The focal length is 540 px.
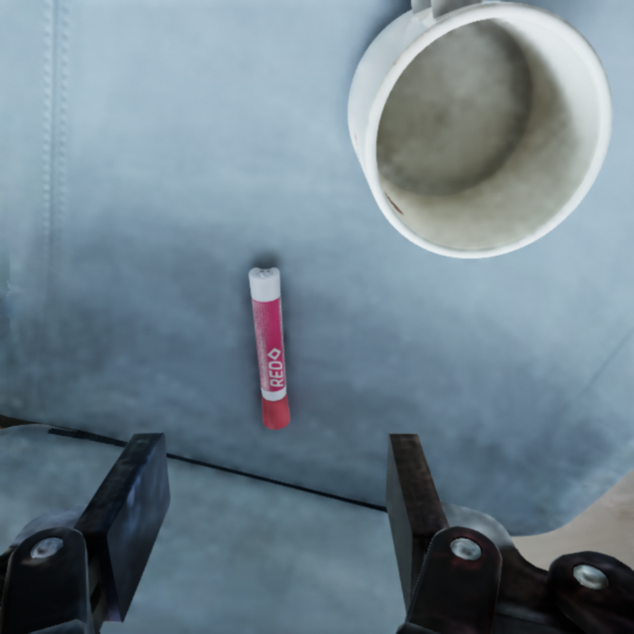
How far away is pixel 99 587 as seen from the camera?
0.100m

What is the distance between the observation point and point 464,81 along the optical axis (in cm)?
27.3

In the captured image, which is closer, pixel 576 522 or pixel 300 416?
pixel 300 416

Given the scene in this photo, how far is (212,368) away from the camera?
368 mm

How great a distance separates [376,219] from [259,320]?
94mm

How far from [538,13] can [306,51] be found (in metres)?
0.129

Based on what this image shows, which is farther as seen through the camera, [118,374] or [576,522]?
[576,522]

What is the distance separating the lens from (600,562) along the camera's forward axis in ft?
0.289

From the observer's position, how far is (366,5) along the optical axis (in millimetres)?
260

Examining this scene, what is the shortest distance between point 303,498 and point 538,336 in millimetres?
220

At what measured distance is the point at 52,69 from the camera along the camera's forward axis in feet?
0.855

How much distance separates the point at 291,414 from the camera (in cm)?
38.7

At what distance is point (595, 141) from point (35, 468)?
0.388 metres

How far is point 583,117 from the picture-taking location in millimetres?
203

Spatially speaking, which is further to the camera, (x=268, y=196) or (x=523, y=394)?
(x=523, y=394)

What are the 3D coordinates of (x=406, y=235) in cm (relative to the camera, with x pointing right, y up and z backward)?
(3.5, 3.2, -20.9)

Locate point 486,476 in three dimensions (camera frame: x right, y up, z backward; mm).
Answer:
(128, -120, -403)
